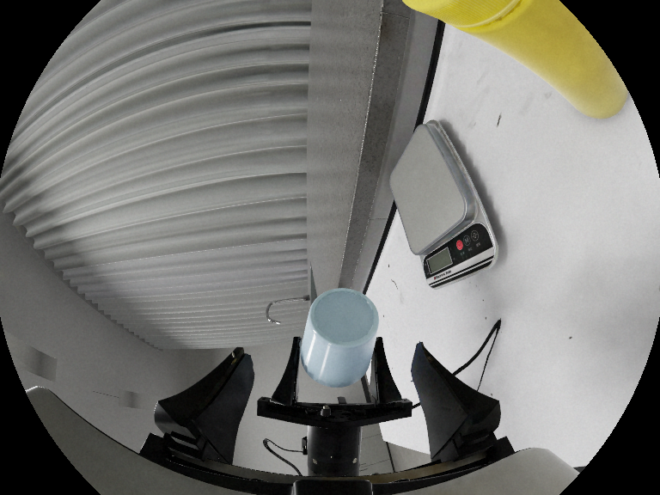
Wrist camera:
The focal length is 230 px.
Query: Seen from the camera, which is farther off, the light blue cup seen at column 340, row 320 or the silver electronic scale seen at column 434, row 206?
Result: silver electronic scale
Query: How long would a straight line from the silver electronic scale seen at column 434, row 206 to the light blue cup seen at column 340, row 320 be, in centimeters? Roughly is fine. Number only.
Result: 18
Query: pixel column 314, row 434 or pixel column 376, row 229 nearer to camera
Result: pixel column 314, row 434
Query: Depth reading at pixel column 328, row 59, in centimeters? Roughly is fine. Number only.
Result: 40
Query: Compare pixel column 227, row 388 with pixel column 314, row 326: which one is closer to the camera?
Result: pixel column 227, row 388
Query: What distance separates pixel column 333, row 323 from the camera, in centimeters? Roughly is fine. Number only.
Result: 17
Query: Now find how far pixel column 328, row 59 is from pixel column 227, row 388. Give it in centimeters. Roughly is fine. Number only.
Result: 59
